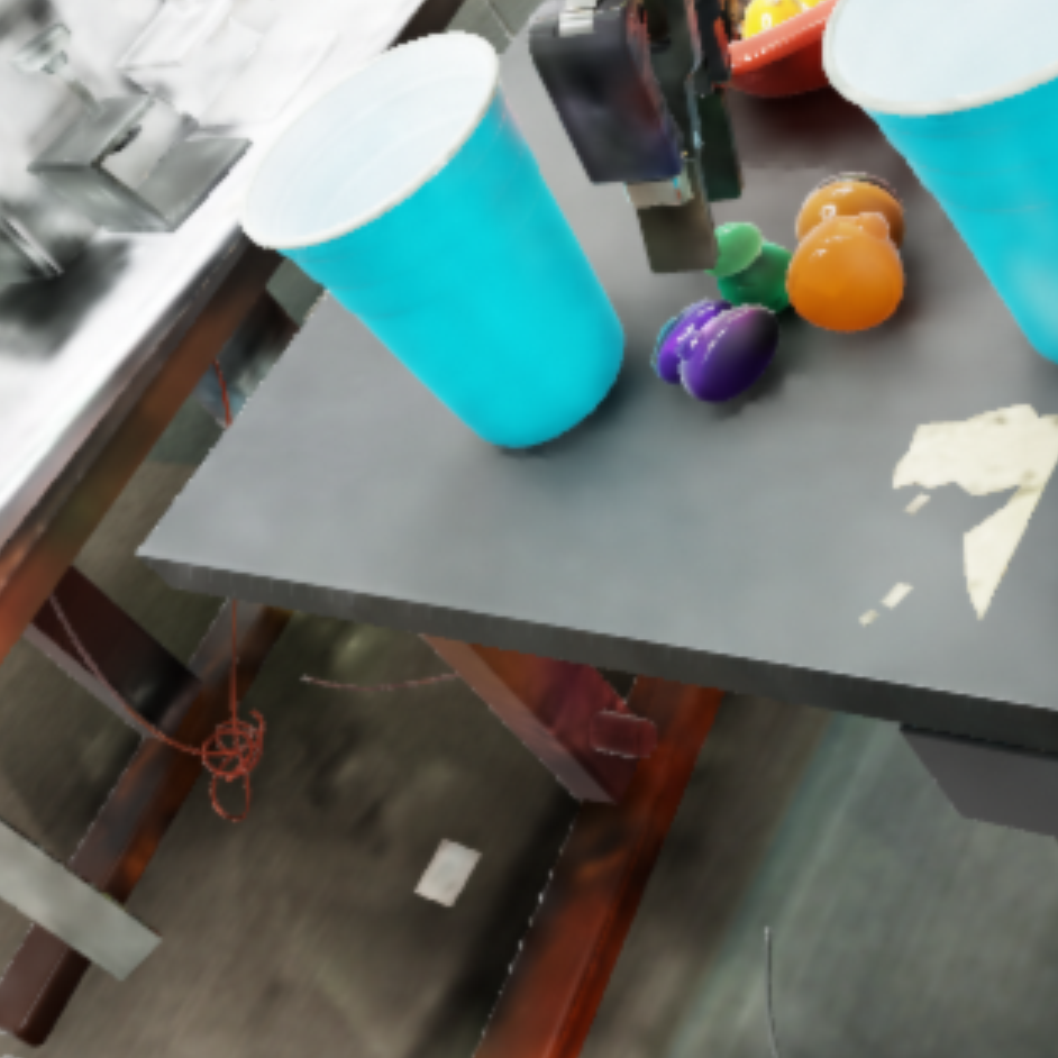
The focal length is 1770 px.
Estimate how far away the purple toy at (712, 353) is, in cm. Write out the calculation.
Physical size ≈ 3.1 cm
Endpoints: (692, 394), (736, 306)
Size in pixels = √((736 − 692)² + (394 − 306)²) = 98 px
Depth = focal length × physical size / size in pixels = 1770 × 3.1 / 98 = 56.0 cm
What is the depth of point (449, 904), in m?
1.500
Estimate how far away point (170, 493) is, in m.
2.180
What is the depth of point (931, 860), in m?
1.296
